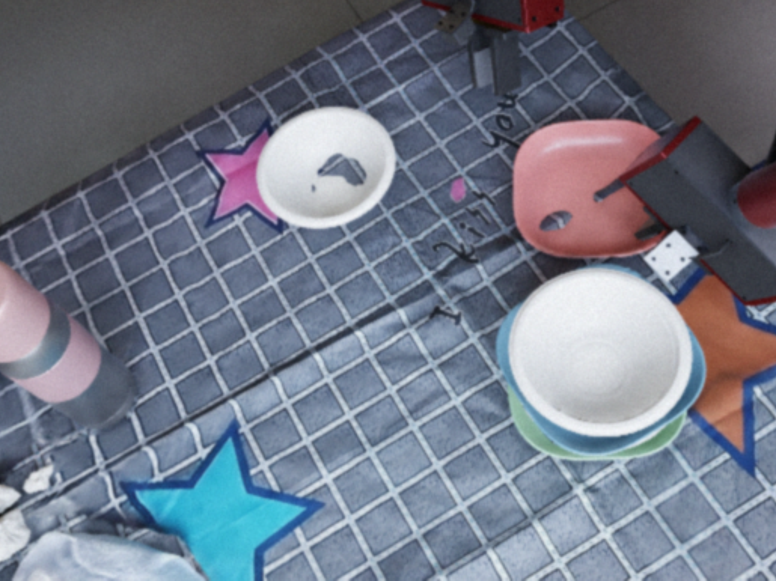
will need to grip the white bowl at (604,331), how wide is it
A. 0.14 m
B. 0.08 m

A

From the camera, how far is the white bowl at (604,331)?
A. 1.68 m
B. 0.81 m

B

Range to the white tissue paper at (11,533)?
A. 0.21 m
B. 0.10 m
C. 0.85 m
D. 0.42 m

C

Depth estimate for the bottle at (101,398), please.
A. 0.86 m
B. 0.52 m
C. 0.32 m

A

